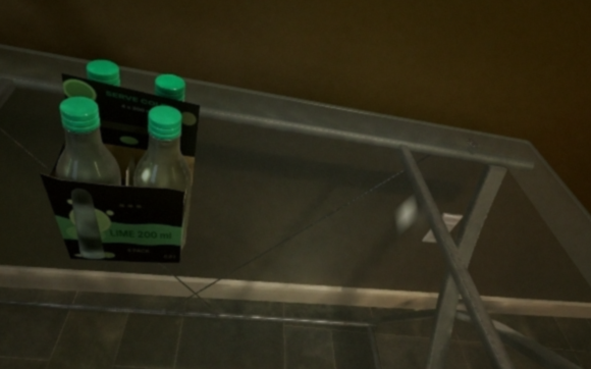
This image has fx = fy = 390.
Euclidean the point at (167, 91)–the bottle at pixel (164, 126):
0.050 m.
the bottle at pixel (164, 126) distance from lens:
0.296 m.
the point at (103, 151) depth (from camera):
0.312 m.
